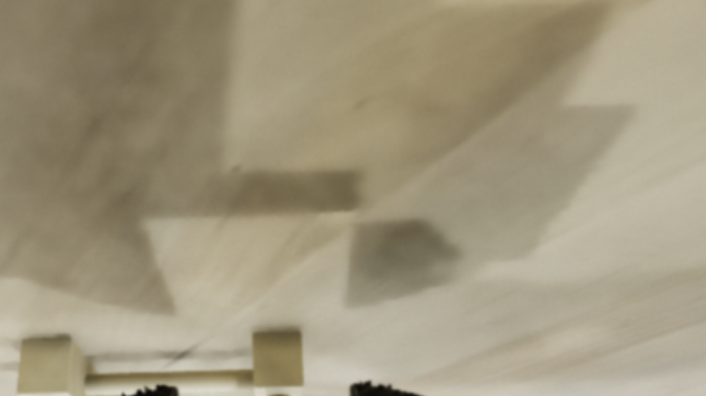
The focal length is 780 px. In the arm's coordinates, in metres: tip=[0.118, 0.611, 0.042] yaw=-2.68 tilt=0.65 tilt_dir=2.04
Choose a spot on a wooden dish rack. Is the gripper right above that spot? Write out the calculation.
Wooden dish rack: pixel (60, 368)
Going straight down, the gripper lands at: (262, 304)
Offset right in the image ≈ -0.059 m
Offset up in the image ≈ -0.021 m
Image right, in the arm's axes = (cos(yaw), sin(yaw)) = (cos(-2.68), sin(-2.68)) = (-0.895, -0.445)
Image up, in the arm's axes = (-sin(yaw), cos(yaw)) = (0.445, -0.895)
Move = offset right × image right + offset up × image up = -0.059 × (-0.895, -0.445) + (-0.021) × (0.445, -0.895) = (0.043, 0.045) m
Target = tip + move = (0.118, 0.611) + (0.043, 0.045) = (0.161, 0.656) m
Length of the move = √(0.043² + 0.045²) = 0.062 m
Lined up (within 0.02 m)? 0.062 ≥ 0.02, so no
